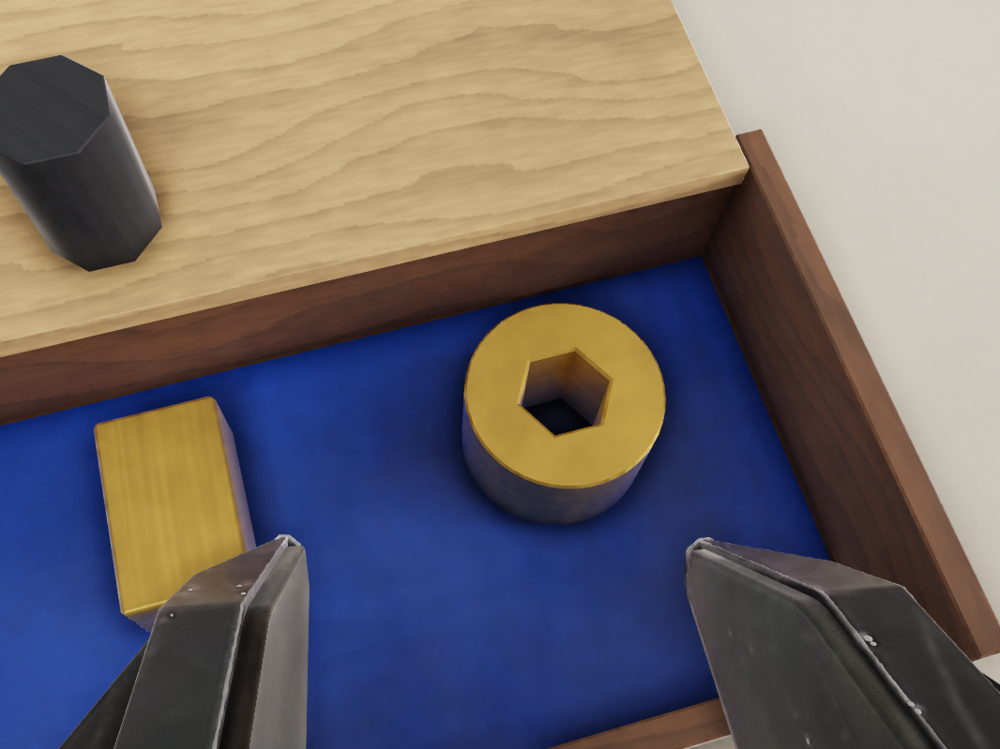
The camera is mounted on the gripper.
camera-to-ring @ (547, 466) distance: 0.130 metres.
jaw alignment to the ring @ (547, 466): 0.009 metres right and 0.001 metres up.
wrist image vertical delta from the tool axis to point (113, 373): 0.006 metres up.
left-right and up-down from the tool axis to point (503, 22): 0.007 metres right and 0.051 metres up.
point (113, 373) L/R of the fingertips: Left.
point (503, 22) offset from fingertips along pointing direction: 0.063 metres.
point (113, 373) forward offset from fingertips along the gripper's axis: 0.046 metres.
